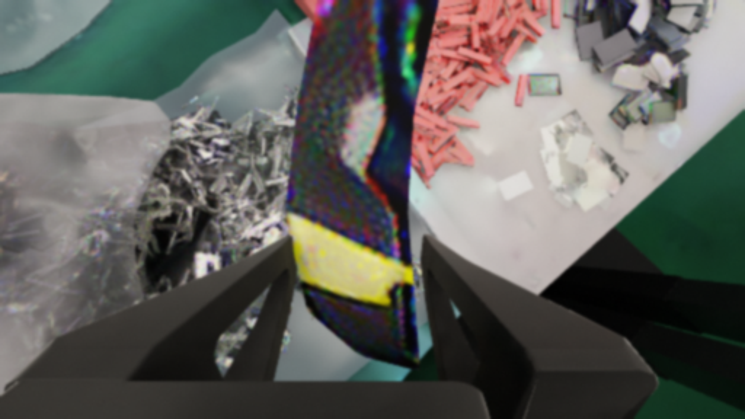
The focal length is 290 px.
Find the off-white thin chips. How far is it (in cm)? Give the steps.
Location: (606, 182)
Edges: (543, 128), (608, 207)
Apparent span = sqrt((608 - 543)^2 + (207 - 128)^2) = 102 px
Real span ≈ 8.9 cm
Distance = focal length * real span / apparent span = 290 * 8.9 / 102 = 25.3 cm
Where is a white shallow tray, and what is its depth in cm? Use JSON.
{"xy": [527, 248], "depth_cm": 24.6}
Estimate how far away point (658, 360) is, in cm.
42.7
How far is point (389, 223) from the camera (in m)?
0.11
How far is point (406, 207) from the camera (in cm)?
10.5
